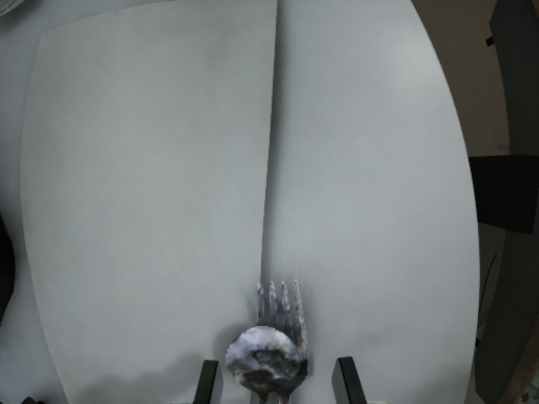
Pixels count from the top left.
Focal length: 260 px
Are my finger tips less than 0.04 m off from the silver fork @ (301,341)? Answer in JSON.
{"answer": true}
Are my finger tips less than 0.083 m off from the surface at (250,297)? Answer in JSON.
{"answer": true}
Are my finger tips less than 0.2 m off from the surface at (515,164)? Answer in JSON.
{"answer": false}
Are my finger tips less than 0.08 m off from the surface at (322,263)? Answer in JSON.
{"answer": true}
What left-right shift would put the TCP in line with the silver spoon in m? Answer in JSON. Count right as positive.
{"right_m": -0.003}
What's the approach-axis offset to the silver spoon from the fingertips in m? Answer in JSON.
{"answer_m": 0.007}
